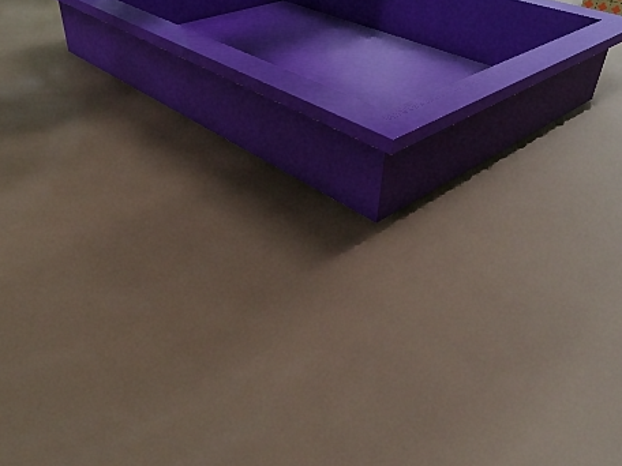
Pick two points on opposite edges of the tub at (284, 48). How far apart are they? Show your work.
Real span ≈ 38.4 cm
Edge pixels: (61, 18), (540, 128)
Apparent span = √((540 - 61)² + (128 - 18)²) = 491 px
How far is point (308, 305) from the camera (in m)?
0.275
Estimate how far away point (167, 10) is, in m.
0.574
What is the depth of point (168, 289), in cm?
28.2
